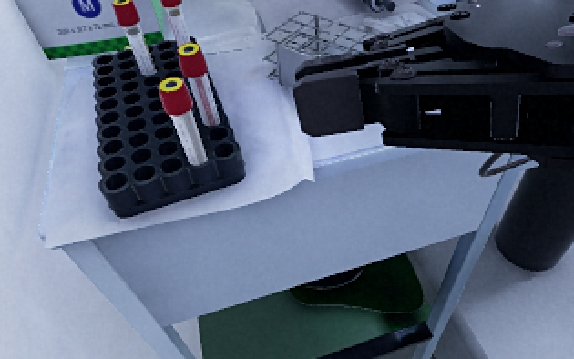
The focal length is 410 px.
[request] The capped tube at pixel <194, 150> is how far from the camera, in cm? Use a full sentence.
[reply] The distance from the camera to the capped tube at pixel <194, 150> is 26.8 centimetres.
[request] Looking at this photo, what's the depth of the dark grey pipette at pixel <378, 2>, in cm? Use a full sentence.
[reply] Seen from the camera, the dark grey pipette at pixel <378, 2> lies at a depth of 44.4 centimetres.
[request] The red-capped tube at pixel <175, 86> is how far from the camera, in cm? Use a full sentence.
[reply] From where the picture was taken, the red-capped tube at pixel <175, 86> is about 23.4 centimetres away.
